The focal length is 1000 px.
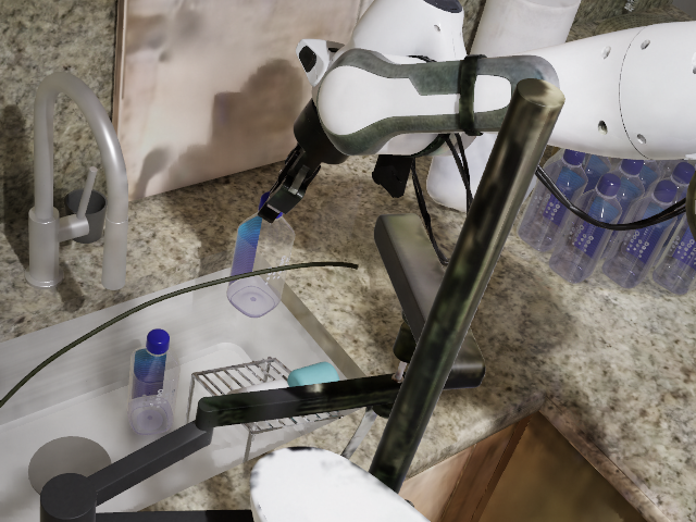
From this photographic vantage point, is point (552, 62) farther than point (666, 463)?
No

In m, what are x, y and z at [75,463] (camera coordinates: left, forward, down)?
(0.373, 1.363, 0.278)

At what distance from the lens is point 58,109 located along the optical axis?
1306 millimetres

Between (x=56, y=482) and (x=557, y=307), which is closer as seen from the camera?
(x=56, y=482)

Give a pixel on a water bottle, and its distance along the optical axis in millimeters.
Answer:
(161, 387), 1354 millimeters

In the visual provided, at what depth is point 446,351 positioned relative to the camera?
2.187 ft

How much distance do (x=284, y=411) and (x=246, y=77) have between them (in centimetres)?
74.8

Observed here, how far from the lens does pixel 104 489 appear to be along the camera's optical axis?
2.416ft

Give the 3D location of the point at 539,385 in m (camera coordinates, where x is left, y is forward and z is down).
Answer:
(-0.260, 1.347, 0.169)

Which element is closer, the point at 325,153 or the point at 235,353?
the point at 325,153

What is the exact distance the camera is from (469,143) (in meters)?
1.004

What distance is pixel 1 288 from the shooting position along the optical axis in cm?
128.5

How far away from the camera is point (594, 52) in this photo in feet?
2.626

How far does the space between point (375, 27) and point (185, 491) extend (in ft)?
1.796

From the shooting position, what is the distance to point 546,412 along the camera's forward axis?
4.403 feet

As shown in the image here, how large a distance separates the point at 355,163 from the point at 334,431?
1.844ft

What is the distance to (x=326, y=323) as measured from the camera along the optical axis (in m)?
1.354

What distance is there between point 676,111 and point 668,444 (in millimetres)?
688

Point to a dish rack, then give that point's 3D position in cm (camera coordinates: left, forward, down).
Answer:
[215,371], at (17.3, 129.9, 14.4)
